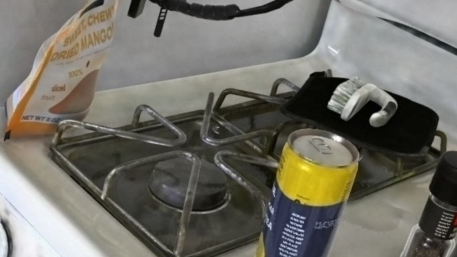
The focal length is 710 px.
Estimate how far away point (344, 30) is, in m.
1.038
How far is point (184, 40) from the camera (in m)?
0.922
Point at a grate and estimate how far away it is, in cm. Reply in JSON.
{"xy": [274, 98], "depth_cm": 85.0}
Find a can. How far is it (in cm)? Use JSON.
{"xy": [321, 186], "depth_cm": 50.0}
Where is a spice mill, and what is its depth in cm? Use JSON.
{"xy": [439, 234], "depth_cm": 63.1}
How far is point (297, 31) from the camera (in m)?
1.076
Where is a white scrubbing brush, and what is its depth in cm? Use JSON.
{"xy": [339, 102], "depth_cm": 80.5}
